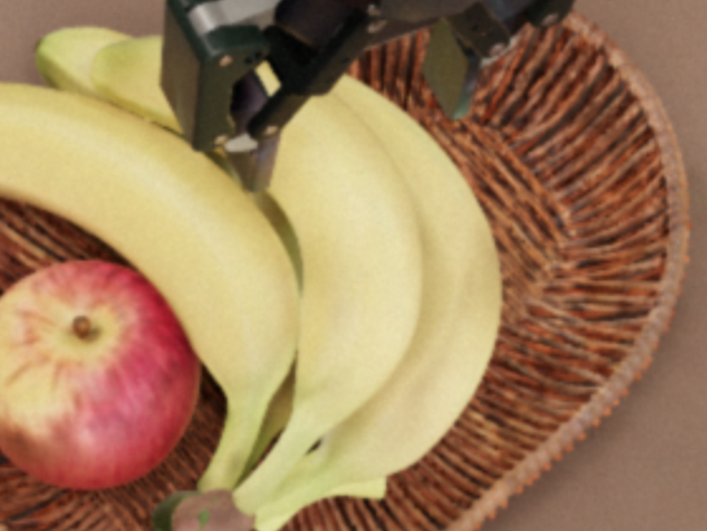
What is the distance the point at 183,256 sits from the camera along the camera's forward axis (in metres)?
1.509

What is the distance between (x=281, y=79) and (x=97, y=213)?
0.121 meters

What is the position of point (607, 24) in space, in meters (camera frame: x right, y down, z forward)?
(0.091, -0.086, 1.649)

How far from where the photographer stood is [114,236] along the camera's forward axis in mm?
1522

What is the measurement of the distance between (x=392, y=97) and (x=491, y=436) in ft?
0.455

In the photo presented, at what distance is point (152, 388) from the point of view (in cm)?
150.1

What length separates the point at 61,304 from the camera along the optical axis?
1513 mm

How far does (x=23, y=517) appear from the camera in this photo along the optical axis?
5.117 ft

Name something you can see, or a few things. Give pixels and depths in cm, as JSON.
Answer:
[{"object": "red apple", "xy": [119, 365], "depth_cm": 149.7}]

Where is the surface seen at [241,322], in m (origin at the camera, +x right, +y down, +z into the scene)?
(-0.036, 0.018, 1.495)

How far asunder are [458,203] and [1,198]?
6.60 inches

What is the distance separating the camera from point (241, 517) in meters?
1.488

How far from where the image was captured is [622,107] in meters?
1.635

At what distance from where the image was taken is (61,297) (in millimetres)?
1514
